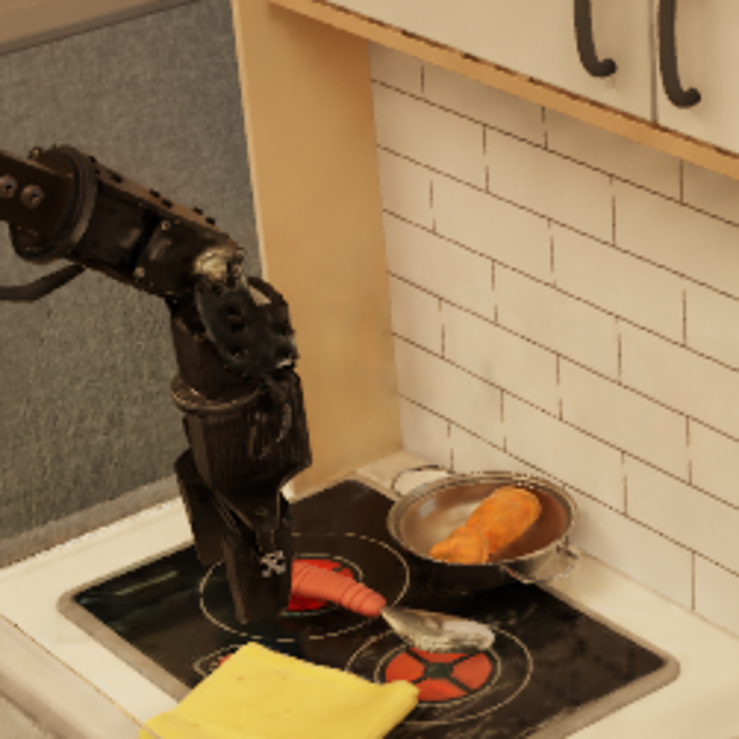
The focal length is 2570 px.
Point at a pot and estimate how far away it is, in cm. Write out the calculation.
Pixel: (437, 513)
Edges: (386, 521), (567, 535)
Size in pixels = √((567 - 386)² + (535 - 521)²) = 182 px
True size ≈ 9.5 cm
Depth = focal length · true size / size in pixels = 2570 · 9.5 / 182 = 134.1 cm
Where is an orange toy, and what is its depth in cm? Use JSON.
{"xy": [496, 519], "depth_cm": 132.8}
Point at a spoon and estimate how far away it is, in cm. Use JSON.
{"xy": [466, 640], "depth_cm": 126.5}
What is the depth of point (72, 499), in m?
1.55
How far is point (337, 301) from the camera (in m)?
1.40
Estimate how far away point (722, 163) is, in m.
1.06
